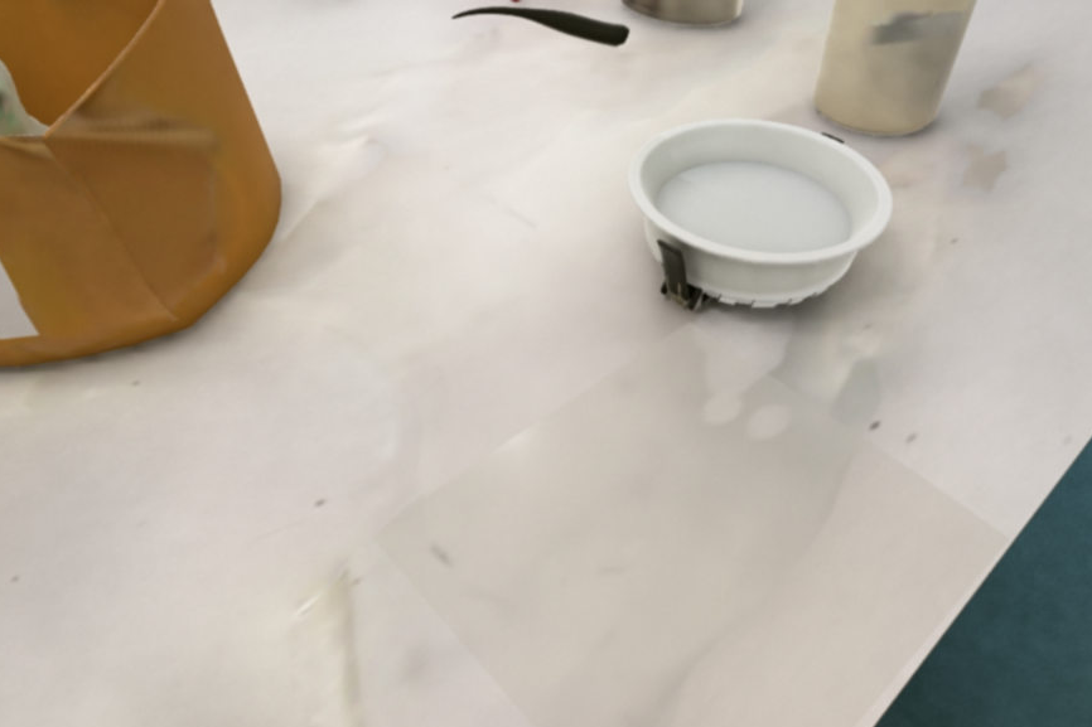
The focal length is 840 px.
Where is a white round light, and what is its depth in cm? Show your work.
Position in the image: (718, 187)
Opposite edges: (644, 217), (892, 206)
Apparent size = sqrt((892 - 644)**2 + (217 - 206)**2) = 248 px
Actual size ~ 15.2 cm
Distance = focal length * actual size / apparent size = 840 * 15.2 / 248 = 51.5 cm
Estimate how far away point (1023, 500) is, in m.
0.42
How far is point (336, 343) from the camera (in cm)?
49.0
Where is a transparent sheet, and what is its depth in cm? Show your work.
Position in the image: (801, 575)
Opposite edges: (517, 434), (861, 718)
Apparent size = sqrt((861 - 517)**2 + (718 - 434)**2) = 446 px
Actual size ~ 20.4 cm
Distance = focal length * actual size / apparent size = 840 * 20.4 / 446 = 38.4 cm
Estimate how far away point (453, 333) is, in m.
0.50
